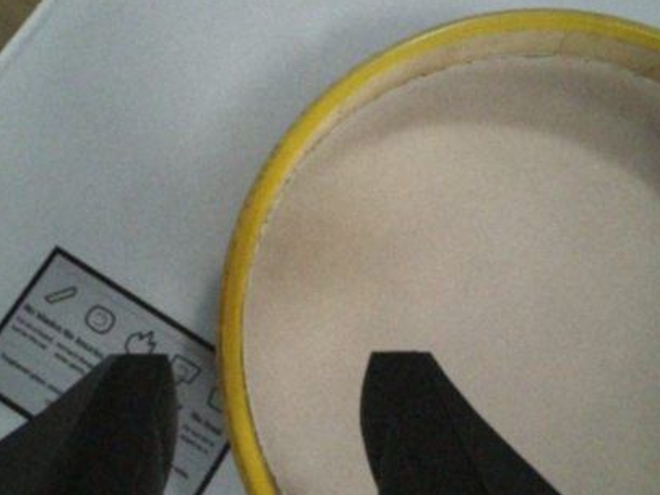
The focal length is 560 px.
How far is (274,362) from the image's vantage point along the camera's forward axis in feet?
0.635

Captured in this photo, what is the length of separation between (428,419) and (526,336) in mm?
121

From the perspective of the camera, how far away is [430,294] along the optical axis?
0.673 ft

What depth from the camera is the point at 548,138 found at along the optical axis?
0.220 meters

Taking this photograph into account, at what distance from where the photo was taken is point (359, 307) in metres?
0.201

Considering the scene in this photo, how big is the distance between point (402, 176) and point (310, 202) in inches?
1.43

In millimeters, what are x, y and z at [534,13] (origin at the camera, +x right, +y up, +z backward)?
(65, 75, -183)

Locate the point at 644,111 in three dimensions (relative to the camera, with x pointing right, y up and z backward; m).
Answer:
(0.118, 0.051, -0.219)

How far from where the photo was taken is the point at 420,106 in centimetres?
21.6

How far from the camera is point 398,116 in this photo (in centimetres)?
21.4

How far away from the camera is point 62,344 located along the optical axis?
0.693ft

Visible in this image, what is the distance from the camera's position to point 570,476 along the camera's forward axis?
0.200 meters

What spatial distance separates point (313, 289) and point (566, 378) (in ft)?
0.313

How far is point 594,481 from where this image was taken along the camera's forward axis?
20.1 cm

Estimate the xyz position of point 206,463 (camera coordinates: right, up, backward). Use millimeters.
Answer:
(-47, -81, -211)

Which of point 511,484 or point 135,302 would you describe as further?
point 135,302

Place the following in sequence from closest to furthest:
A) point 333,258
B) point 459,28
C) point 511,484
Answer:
point 511,484 → point 459,28 → point 333,258

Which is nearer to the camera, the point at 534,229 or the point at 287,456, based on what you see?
the point at 287,456

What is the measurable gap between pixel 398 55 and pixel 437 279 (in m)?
0.080

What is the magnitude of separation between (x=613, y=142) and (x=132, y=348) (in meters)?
0.203

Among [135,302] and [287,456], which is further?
[135,302]

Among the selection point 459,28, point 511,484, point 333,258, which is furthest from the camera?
point 333,258

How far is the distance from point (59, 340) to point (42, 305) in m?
0.015
